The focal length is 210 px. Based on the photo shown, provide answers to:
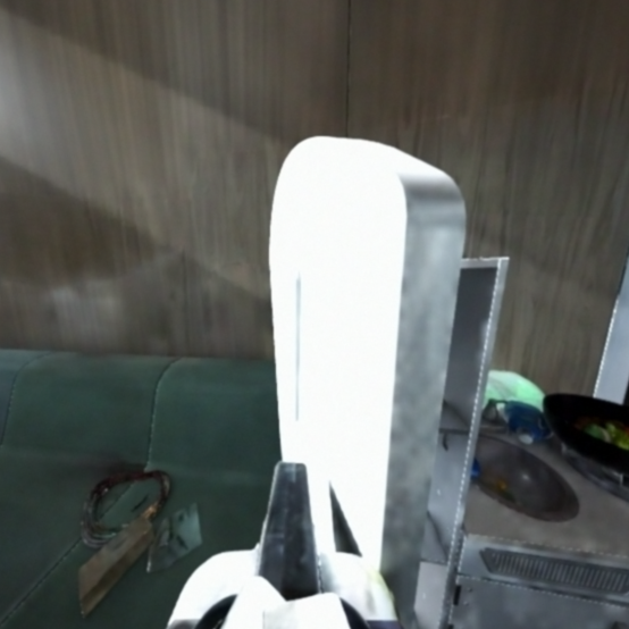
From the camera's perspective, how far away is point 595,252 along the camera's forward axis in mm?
877

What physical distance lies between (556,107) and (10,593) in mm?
2153

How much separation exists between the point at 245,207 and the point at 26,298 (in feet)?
4.440

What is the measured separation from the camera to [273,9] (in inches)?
30.25

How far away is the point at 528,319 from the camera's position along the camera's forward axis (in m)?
0.931

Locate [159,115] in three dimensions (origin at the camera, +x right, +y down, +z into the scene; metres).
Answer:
(-0.680, -0.863, 0.845)

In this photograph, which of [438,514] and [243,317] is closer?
[438,514]

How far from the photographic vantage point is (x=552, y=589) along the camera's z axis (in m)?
0.343

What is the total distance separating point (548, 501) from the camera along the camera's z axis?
408 mm

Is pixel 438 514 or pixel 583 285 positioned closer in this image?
pixel 438 514

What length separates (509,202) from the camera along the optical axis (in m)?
0.857

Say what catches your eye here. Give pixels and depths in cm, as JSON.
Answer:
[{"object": "sink basin", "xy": [553, 494], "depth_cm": 40.9}, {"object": "brown flat block", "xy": [134, 542], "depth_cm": 55.3}]

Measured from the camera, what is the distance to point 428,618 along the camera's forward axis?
43.0cm

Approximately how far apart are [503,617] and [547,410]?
1.098 ft

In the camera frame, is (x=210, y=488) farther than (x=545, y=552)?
Yes

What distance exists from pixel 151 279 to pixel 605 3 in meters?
1.920

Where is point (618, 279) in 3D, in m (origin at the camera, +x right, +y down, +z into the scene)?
(1.108, -0.133, 0.891)

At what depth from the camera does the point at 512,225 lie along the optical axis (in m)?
0.871
